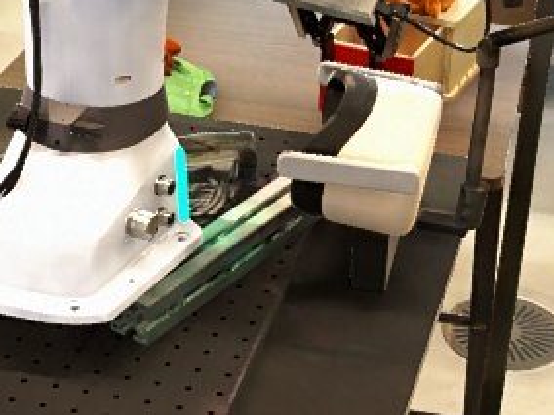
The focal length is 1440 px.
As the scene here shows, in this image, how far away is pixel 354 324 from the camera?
1251 millimetres

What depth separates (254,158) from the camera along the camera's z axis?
55.39 inches

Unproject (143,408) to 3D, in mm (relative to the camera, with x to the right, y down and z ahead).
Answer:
(-102, 155, 1126)

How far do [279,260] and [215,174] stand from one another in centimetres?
13.1

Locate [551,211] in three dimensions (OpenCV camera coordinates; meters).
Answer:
(0.561, 0.008, 2.922)

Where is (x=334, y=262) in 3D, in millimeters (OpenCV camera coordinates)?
(53, 51, 1336)

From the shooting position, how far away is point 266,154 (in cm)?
148.7

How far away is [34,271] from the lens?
113.7 centimetres

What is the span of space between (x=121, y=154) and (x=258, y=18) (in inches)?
33.39

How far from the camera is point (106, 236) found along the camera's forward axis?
1138 millimetres

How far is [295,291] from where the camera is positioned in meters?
1.292

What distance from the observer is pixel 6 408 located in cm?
112.2

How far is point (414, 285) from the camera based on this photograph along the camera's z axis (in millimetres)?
1306

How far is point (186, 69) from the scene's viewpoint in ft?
5.900

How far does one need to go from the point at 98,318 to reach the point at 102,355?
2.48 inches

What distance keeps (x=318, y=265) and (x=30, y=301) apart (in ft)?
0.982
